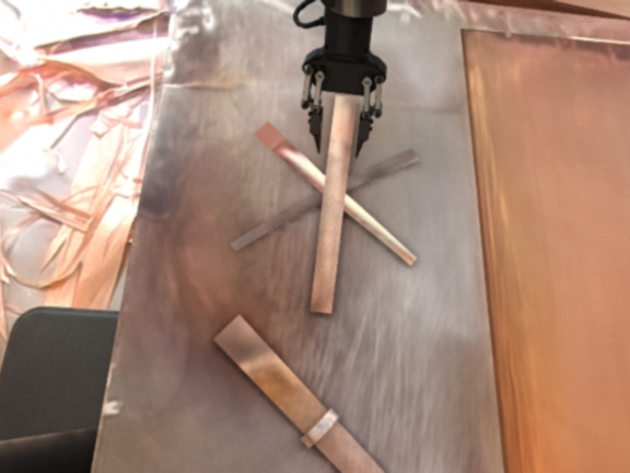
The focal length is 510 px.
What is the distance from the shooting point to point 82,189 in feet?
4.84

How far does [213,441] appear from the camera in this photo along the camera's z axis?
0.56 meters

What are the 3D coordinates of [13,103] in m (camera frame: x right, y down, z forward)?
(-0.873, -0.387, 1.544)

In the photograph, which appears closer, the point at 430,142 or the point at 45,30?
the point at 430,142

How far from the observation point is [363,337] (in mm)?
591

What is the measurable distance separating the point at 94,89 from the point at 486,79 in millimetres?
1258

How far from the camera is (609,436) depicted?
55.3 cm

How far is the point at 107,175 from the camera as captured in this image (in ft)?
4.87

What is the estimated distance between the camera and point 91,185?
147.9 cm

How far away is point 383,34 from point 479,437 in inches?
21.62

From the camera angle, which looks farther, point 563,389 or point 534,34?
point 534,34

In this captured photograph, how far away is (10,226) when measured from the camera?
1.45 metres

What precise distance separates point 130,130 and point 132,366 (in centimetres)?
108.6

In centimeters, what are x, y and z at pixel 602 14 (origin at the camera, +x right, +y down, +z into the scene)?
(77.4, -59.8, 130.7)

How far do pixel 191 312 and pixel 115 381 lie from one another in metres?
0.11

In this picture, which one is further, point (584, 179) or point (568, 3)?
point (568, 3)

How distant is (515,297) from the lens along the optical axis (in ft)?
1.98

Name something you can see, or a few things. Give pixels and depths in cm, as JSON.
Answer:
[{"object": "silvery-white curved band", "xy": [333, 416], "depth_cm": 54.4}]
